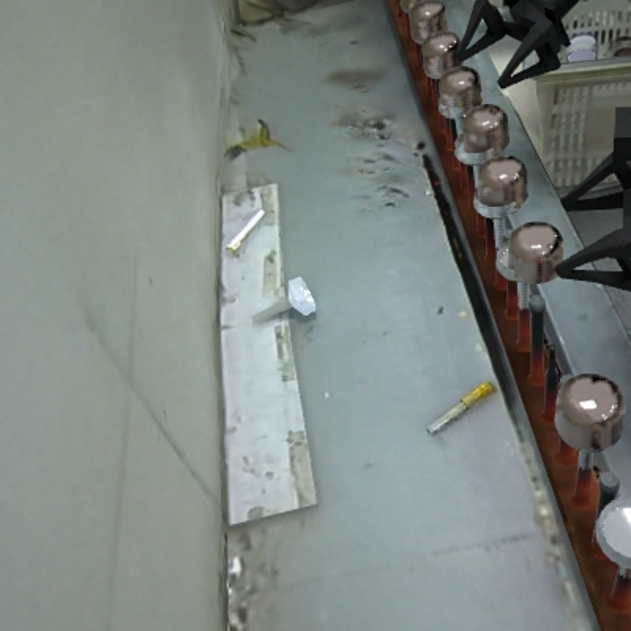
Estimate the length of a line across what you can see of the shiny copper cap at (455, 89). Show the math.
Physical size ≈ 5.3 cm
Endpoints: (438, 89), (480, 89)
Apparent size = 480 − 438 = 42 px
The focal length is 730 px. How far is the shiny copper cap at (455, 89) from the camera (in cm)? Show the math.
Depth = focal length × physical size / apparent size = 730 × 5.3 / 42 = 92.1 cm
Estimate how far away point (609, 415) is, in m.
0.58
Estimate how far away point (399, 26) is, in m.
1.43
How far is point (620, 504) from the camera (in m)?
0.57
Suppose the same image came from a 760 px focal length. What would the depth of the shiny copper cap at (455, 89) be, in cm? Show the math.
Depth = focal length × physical size / apparent size = 760 × 5.3 / 42 = 95.9 cm
